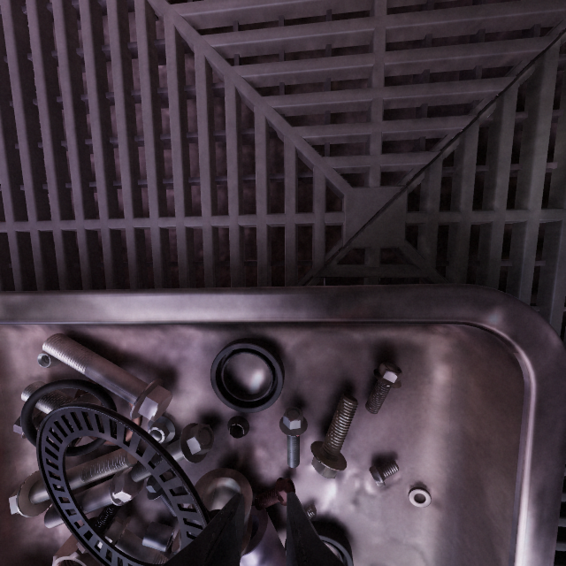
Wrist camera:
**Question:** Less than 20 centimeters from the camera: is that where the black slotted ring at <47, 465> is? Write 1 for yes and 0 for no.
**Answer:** 1

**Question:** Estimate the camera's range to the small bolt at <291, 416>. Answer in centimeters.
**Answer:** 11

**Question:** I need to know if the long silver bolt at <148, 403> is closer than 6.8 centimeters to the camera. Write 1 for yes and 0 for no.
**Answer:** 0

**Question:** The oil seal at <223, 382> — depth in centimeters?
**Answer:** 12

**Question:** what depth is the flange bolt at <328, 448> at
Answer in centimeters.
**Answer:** 11

